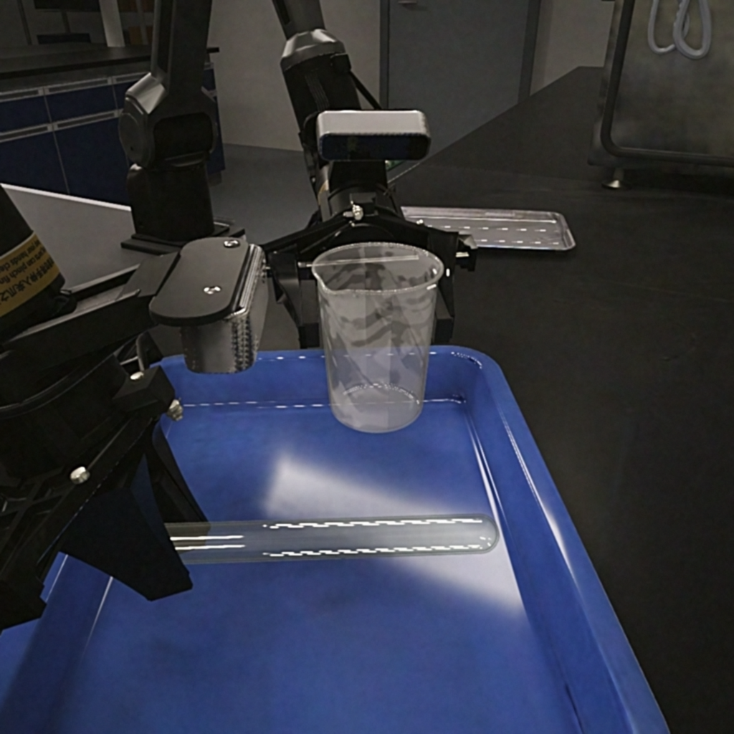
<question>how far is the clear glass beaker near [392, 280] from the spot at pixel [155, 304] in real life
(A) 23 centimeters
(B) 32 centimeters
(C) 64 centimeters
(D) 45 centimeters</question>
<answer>A</answer>
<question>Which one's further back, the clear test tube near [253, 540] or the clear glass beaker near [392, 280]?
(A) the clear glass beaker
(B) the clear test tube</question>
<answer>A</answer>
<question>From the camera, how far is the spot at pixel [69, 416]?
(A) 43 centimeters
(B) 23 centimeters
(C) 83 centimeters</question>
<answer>B</answer>
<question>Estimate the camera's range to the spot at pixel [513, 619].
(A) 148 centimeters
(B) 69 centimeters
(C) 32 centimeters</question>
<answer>C</answer>
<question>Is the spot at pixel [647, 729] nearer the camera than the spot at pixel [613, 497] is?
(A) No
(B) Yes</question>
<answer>B</answer>
